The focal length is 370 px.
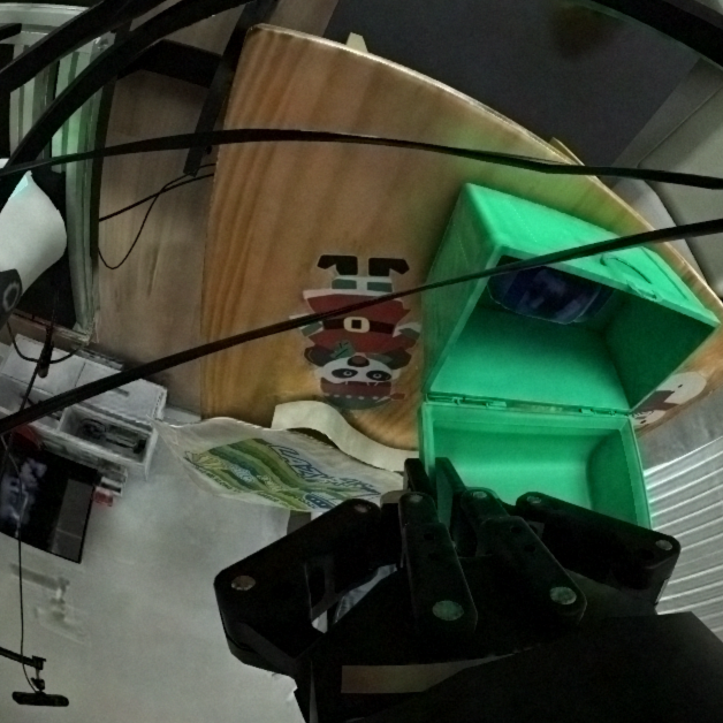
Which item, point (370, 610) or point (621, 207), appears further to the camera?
point (621, 207)

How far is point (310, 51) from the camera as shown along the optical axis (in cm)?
10.2

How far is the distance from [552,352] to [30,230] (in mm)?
493

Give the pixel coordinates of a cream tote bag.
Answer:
(231, 449)

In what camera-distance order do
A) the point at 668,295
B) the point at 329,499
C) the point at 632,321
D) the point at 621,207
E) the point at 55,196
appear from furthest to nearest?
the point at 329,499 > the point at 55,196 > the point at 632,321 > the point at 621,207 > the point at 668,295

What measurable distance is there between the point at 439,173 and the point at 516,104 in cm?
57.5

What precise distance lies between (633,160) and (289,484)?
1.069m

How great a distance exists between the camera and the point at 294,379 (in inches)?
10.96

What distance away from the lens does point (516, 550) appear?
0.075m

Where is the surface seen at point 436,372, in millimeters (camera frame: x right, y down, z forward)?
(31, 4, 151)

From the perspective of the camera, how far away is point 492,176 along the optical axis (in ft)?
0.468

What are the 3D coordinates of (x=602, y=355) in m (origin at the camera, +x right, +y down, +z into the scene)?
(0.151, -0.005, 0.199)

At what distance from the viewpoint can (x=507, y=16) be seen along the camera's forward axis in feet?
1.242

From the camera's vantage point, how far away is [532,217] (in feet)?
0.444

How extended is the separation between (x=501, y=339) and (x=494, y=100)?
22.46 inches

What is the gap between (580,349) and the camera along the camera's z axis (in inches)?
7.77

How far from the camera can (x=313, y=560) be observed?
86mm

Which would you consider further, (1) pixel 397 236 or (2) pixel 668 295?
(1) pixel 397 236
